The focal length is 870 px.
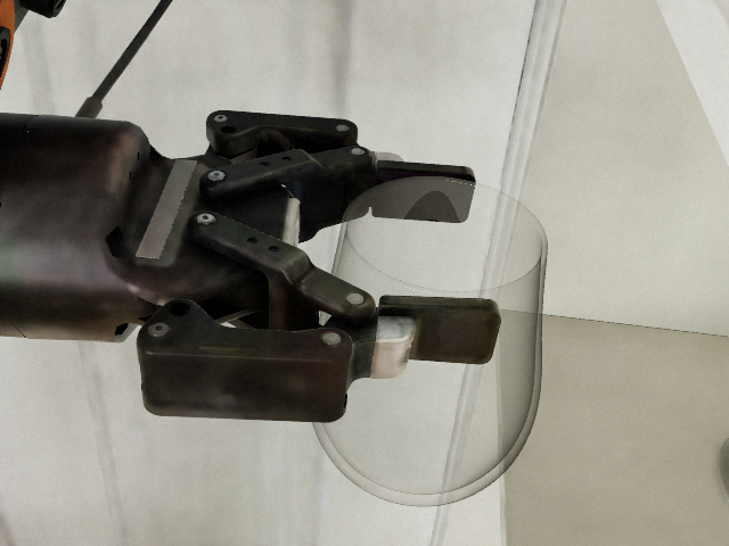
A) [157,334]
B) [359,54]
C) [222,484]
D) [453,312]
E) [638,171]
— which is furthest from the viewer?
[222,484]

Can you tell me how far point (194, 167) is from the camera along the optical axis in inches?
12.22

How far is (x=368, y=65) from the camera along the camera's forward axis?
1.906ft

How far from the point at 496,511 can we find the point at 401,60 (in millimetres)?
308

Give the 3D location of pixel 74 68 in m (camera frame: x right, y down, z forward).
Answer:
(-0.197, -0.139, 0.592)

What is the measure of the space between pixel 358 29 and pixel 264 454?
44.2 cm

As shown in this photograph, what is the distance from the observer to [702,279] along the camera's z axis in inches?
17.59

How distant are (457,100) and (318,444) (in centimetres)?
38.2

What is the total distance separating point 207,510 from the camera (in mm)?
894

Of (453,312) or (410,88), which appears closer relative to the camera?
(453,312)

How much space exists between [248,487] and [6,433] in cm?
23.6

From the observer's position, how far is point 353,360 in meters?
0.252

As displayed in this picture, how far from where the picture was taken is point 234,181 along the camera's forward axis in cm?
29.5

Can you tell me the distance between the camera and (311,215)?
322 mm

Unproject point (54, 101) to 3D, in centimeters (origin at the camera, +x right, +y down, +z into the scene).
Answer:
(-21.7, -12.0, 60.8)

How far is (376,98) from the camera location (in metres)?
0.596

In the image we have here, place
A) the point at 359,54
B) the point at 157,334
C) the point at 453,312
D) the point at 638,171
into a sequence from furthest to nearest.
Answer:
the point at 359,54, the point at 638,171, the point at 453,312, the point at 157,334

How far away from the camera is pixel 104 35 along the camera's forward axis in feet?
1.883

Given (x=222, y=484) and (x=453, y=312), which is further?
(x=222, y=484)

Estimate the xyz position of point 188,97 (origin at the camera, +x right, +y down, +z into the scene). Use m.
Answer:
(-0.122, -0.122, 0.602)

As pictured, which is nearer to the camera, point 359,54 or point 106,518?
point 359,54

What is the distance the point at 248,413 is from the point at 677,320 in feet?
0.970

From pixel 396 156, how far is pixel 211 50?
28.9cm
